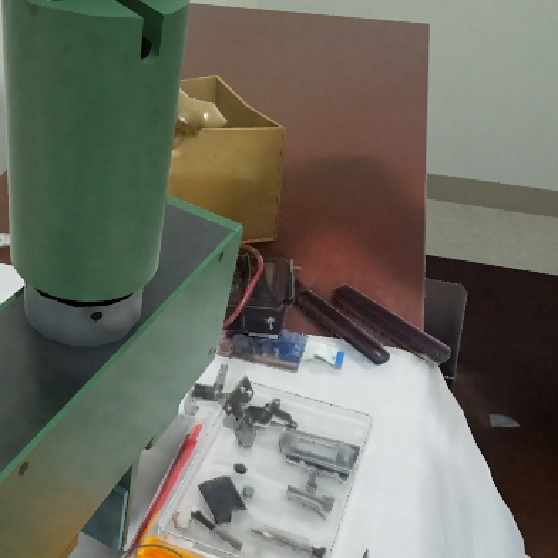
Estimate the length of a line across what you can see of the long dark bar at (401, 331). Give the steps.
Real size ≈ 9.8 cm
Endpoints: (334, 289), (447, 360)
Size in pixels = sqrt((447 - 334)^2 + (360 - 289)^2) = 133 px
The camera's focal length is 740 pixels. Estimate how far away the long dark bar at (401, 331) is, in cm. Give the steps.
Depth = focal length * real size / size in pixels = 740 * 9.8 / 133 = 54.5 cm
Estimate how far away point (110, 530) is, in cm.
34.5
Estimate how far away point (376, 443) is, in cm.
43.8
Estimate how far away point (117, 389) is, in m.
0.231
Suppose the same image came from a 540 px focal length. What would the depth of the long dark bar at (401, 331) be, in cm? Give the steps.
Depth = focal length * real size / size in pixels = 540 * 9.8 / 133 = 39.8 cm
